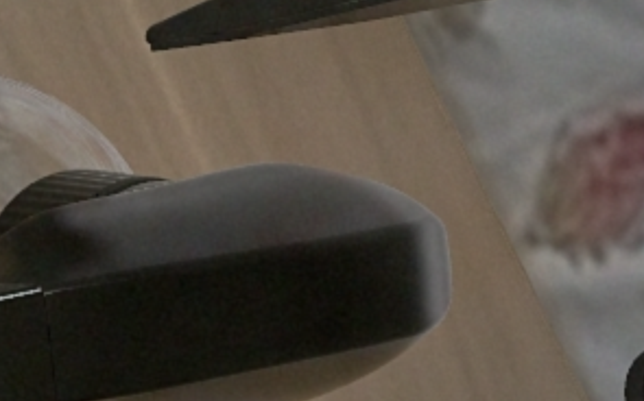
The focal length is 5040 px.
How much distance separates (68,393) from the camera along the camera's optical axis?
1.977 ft

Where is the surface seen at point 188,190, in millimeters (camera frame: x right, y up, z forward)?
(-17, 1, 634)

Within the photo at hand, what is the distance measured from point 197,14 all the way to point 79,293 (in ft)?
0.12

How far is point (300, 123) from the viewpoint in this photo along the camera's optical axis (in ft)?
3.95

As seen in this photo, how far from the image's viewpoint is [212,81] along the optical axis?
117.2cm

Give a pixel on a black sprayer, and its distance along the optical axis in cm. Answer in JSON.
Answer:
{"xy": [230, 306], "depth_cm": 61.6}

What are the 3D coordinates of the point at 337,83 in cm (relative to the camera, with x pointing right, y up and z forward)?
(0.4, 2.9, 123.9)

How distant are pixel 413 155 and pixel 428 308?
62.1 centimetres

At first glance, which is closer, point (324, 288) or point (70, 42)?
point (324, 288)

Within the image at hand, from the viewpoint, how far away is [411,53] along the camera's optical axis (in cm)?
129.4

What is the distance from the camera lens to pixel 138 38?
1.15m

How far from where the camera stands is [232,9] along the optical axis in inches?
23.51

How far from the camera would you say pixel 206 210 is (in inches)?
24.68

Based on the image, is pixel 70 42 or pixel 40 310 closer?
pixel 40 310

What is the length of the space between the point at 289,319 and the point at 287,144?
570 millimetres

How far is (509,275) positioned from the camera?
4.176 ft

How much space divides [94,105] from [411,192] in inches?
6.13
